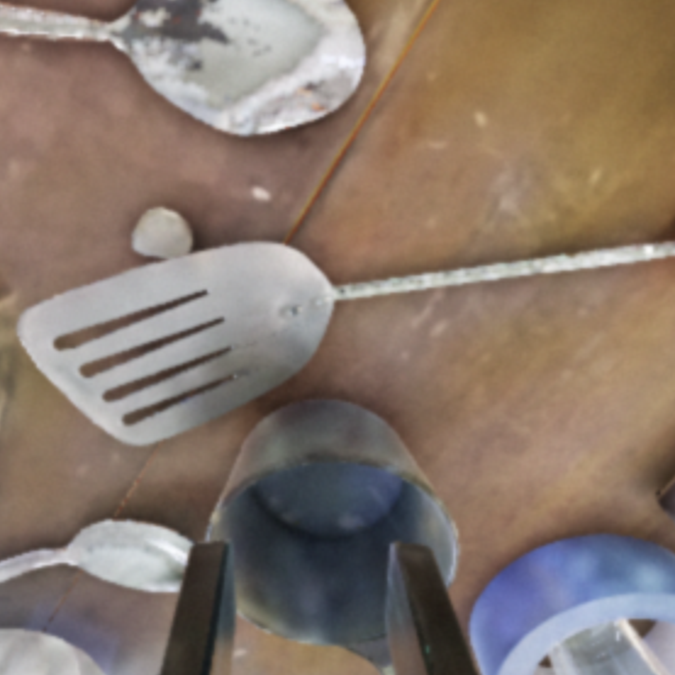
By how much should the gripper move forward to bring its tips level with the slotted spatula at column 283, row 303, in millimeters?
81 millimeters.

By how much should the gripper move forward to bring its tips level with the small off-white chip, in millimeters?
84 millimeters.

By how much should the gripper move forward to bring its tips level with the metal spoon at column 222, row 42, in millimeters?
86 millimeters.

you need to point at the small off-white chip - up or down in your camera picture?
Up.

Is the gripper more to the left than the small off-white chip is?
No.

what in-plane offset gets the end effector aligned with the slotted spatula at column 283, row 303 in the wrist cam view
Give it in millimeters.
Left: 6 millimeters and up: 22 millimeters.

